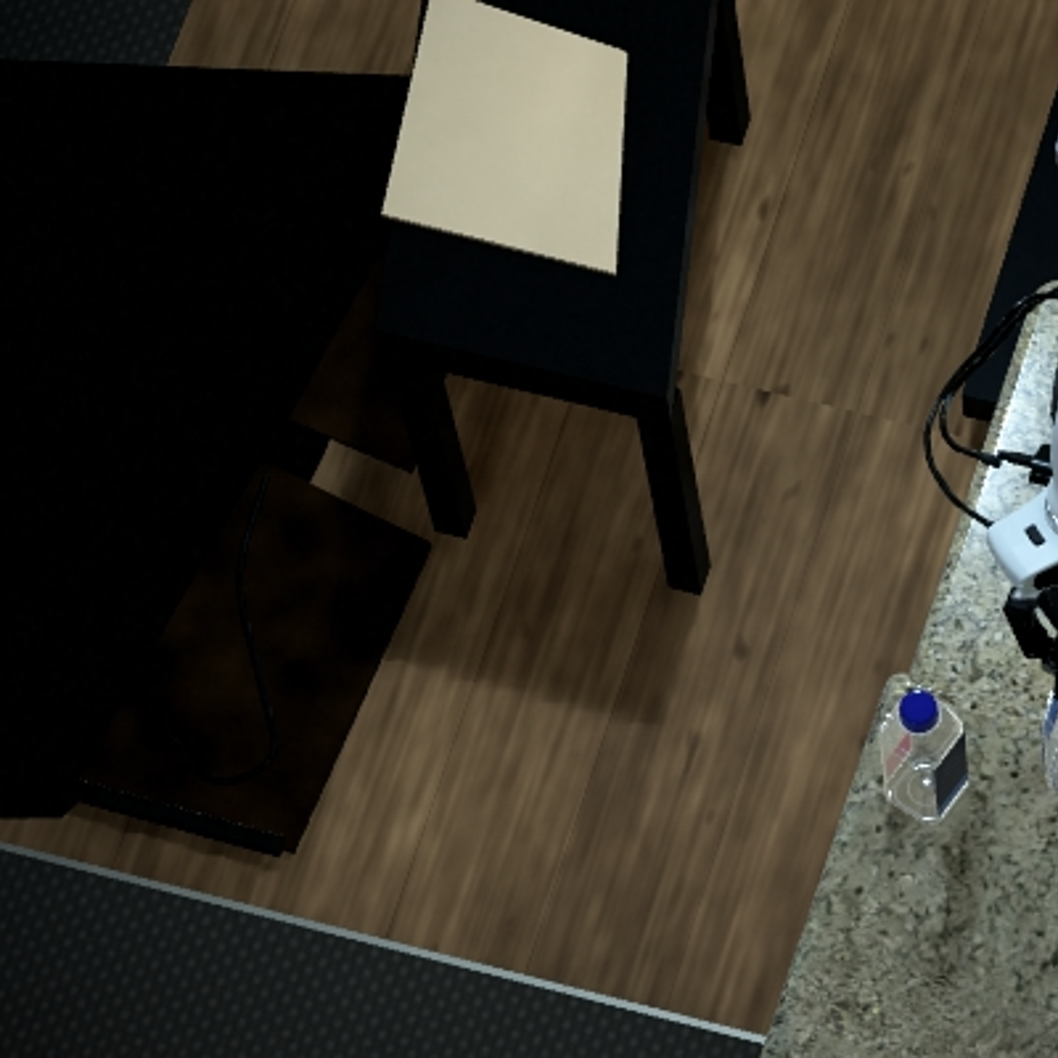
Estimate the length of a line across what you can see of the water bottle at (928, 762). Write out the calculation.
Physical size ≈ 7.1 cm
Edges: (883, 767), (967, 759)
Size in pixels = √((967 − 883)² + (767 − 759)²) = 84 px
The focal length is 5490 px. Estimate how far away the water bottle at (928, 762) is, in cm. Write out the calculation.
Distance = focal length × physical size / size in pixels = 5490 × 7.1 / 84 = 464.0 cm
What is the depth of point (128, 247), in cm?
598.8
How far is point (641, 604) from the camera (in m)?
5.773
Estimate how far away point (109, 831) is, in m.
5.693
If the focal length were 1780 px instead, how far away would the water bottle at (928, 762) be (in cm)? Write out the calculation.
Distance = focal length × physical size / size in pixels = 1780 × 7.1 / 84 = 150.5 cm
